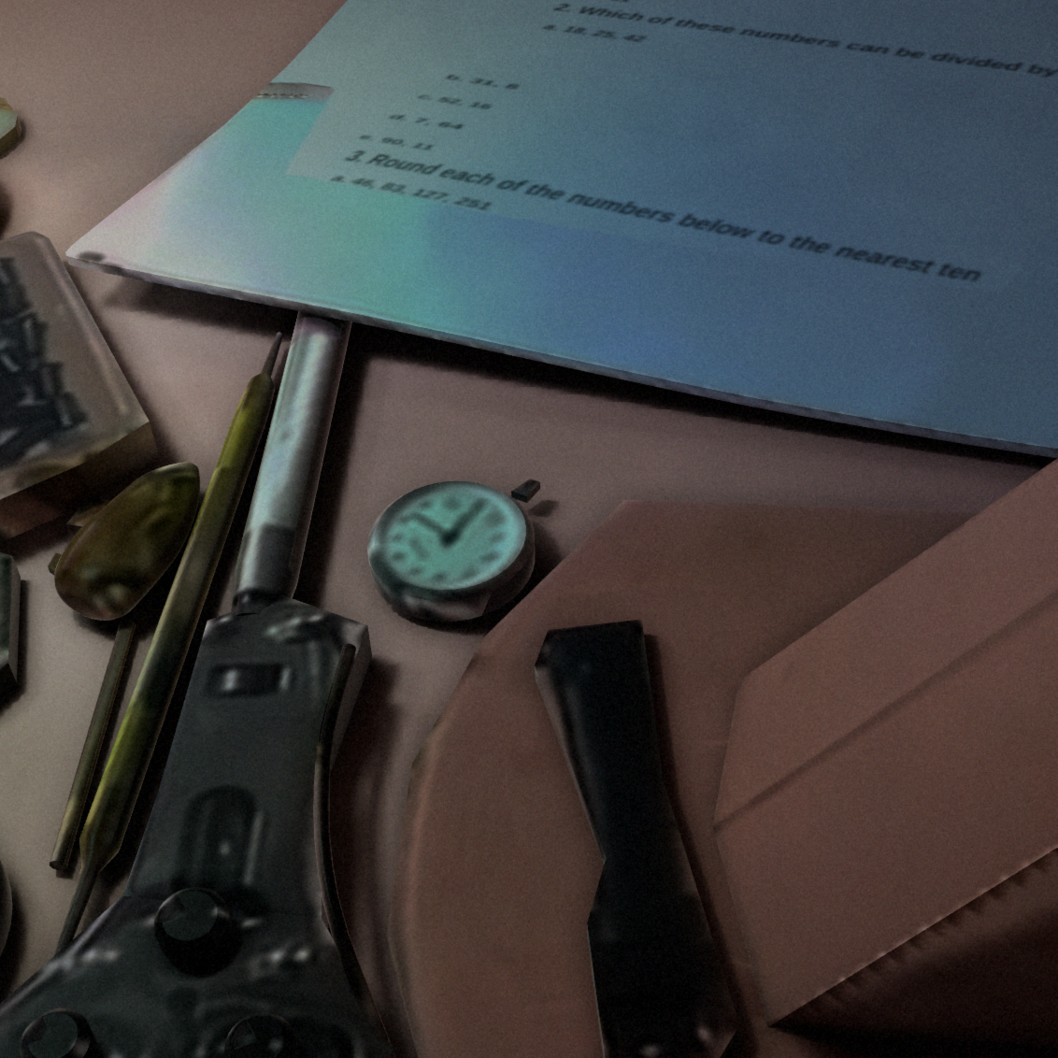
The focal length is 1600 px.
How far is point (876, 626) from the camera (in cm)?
19.4
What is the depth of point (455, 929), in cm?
19.4
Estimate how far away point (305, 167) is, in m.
0.303
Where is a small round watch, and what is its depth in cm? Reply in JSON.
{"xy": [446, 540], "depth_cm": 23.8}
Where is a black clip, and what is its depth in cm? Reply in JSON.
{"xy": [685, 1011], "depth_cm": 18.2}
